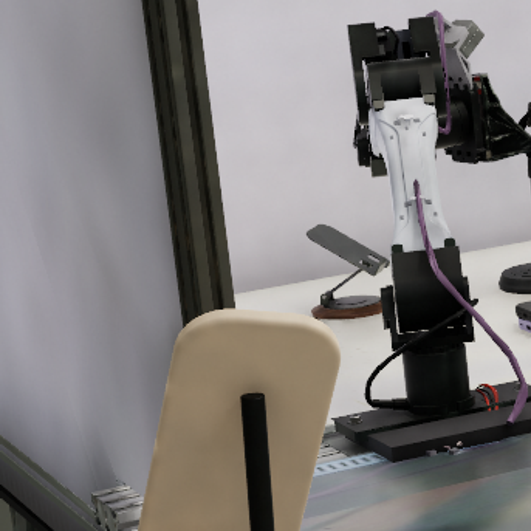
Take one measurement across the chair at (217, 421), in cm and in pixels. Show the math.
True size ≈ 12.4 cm
Endpoints: (161, 410), (321, 442)
Size in the image = √((321 - 161)² + (442 - 410)²) = 163 px
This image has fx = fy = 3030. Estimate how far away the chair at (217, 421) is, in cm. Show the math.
Distance from the camera = focal length × true size / size in the image = 3030 × 12.4 / 163 = 230.5 cm
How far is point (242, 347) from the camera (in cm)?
218.1
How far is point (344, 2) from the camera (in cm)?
368.1
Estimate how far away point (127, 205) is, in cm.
265.4
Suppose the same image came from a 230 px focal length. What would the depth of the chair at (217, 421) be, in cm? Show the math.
Distance from the camera = focal length × true size / size in the image = 230 × 12.4 / 163 = 17.5 cm
